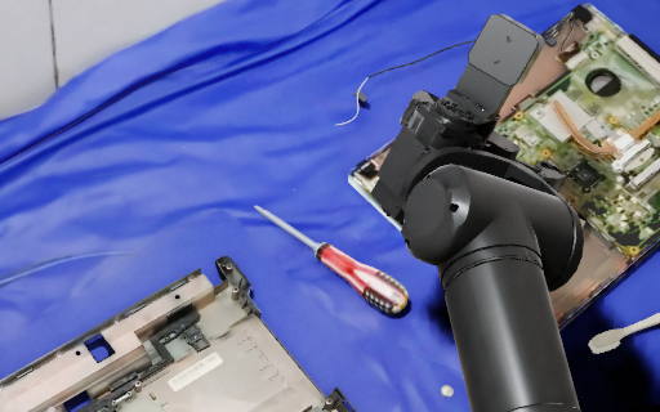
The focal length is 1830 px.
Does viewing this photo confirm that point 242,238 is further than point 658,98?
No

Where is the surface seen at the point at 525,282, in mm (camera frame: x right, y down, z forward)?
(139, 55, 1302)

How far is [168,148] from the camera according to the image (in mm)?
1724

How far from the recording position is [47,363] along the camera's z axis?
61.28 inches

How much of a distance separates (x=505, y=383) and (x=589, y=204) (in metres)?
0.482

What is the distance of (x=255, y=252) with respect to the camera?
1.665 metres

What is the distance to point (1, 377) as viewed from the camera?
5.164 ft

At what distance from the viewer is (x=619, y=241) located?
1.687 meters

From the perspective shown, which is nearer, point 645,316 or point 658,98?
point 645,316

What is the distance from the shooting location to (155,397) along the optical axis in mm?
1564

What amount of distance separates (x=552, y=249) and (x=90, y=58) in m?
0.565

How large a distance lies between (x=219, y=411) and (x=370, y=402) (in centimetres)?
13.2

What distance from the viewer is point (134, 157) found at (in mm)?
1715

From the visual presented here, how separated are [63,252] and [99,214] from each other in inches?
2.07

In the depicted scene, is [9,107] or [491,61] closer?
[491,61]

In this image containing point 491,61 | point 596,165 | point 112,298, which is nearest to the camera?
point 491,61

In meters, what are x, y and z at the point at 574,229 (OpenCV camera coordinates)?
(0.184, 0.018, 1.378)

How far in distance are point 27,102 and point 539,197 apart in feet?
1.880

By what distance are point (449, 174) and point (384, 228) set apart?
361 millimetres

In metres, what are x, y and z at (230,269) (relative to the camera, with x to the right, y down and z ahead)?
(-0.089, 0.057, 1.631)

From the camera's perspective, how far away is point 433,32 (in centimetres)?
182.9

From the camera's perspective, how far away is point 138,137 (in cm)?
172.9

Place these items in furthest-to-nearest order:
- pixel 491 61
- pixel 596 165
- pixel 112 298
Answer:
pixel 596 165
pixel 112 298
pixel 491 61
